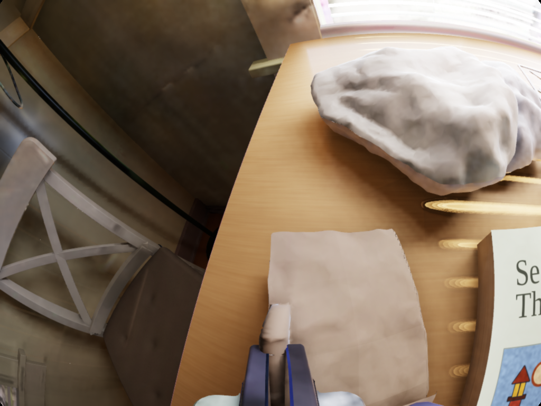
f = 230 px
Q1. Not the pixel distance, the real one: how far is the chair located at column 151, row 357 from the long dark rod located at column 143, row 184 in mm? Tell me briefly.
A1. Best guess: 475 millimetres.

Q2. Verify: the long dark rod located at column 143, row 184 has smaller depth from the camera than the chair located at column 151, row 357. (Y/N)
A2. N.

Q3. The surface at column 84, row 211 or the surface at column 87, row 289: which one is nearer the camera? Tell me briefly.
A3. The surface at column 84, row 211 is closer to the camera.

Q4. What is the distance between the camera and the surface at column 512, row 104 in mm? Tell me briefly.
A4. Roughly 81 millimetres from the viewpoint.

